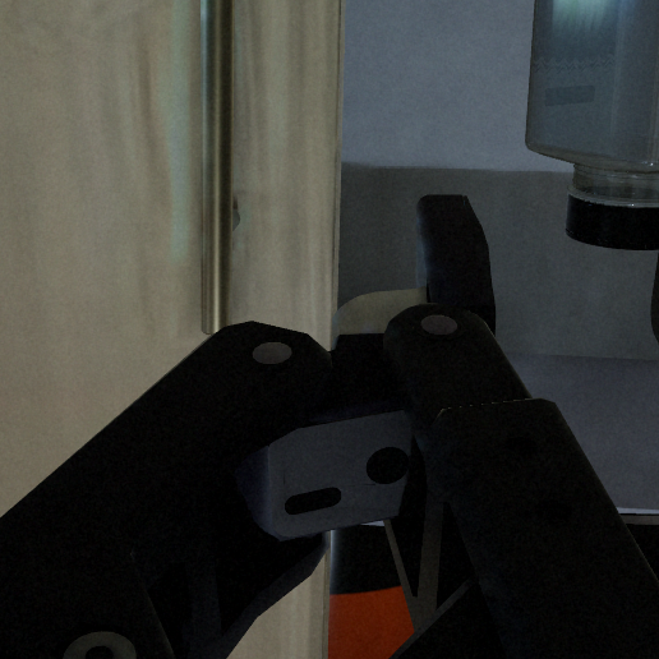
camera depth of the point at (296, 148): 0.445 metres
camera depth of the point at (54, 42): 0.443 metres
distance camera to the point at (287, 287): 0.462 metres
